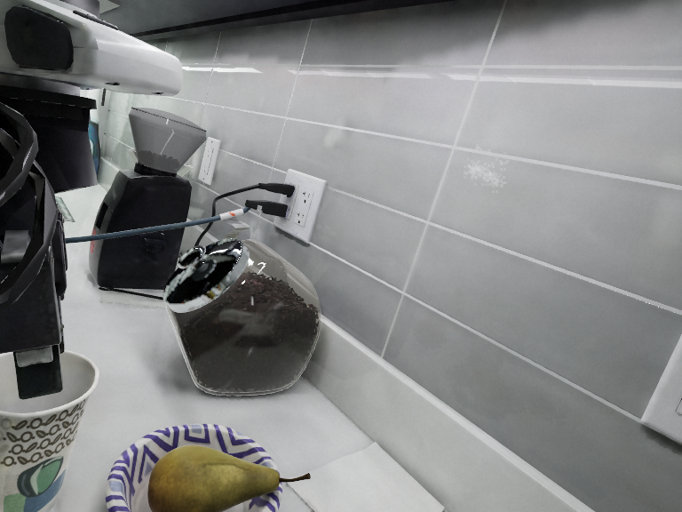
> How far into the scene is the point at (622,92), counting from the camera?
Approximately 395 millimeters.
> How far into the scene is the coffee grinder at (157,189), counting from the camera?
Approximately 770 millimeters.
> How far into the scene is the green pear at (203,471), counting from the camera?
Approximately 341 millimeters.
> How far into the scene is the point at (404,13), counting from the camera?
Approximately 604 millimeters.
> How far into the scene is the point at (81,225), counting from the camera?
Approximately 1102 millimeters.
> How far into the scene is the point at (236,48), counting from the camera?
Approximately 978 millimeters.
